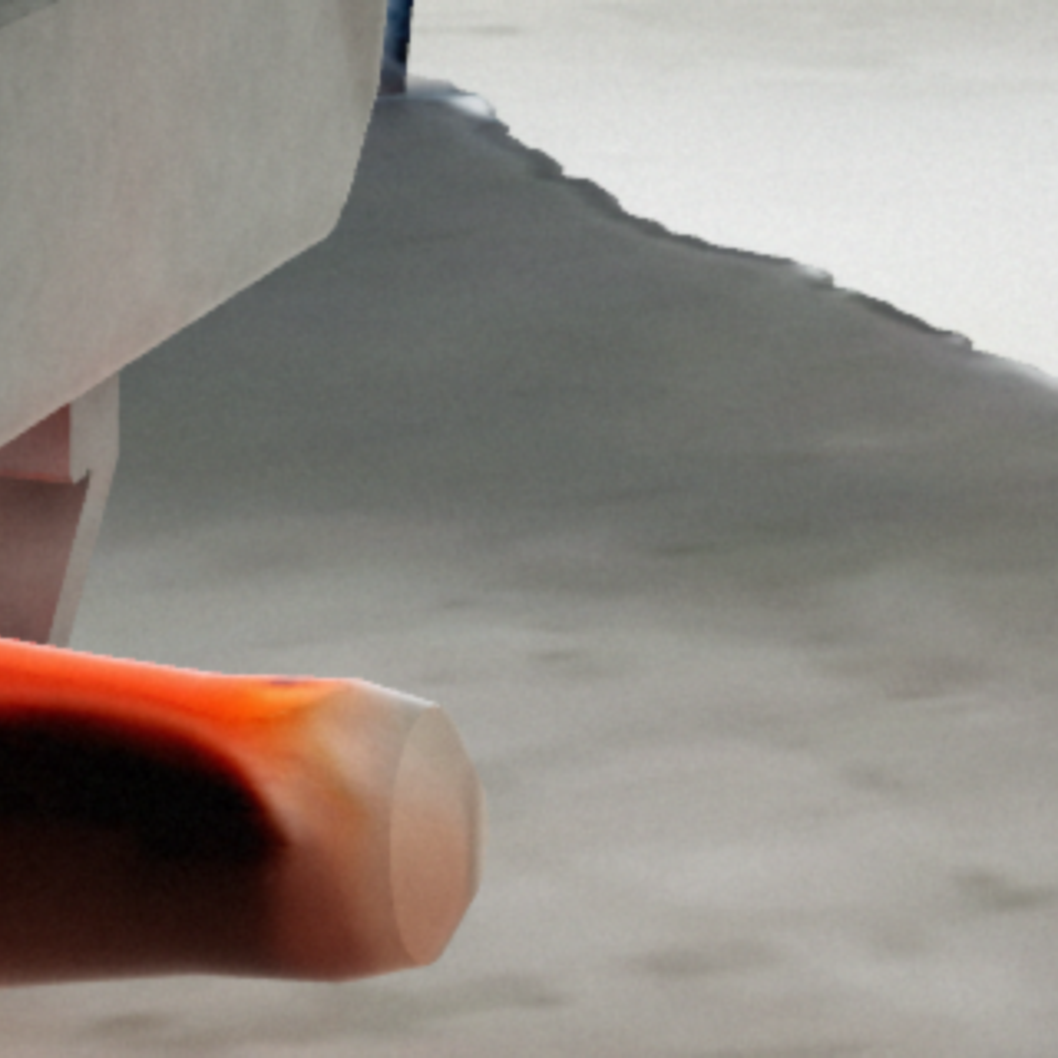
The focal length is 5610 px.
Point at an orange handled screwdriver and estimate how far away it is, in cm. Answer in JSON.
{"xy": [352, 841], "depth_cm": 48.2}
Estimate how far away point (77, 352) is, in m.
0.502
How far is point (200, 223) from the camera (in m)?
0.531
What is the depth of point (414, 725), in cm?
48.7
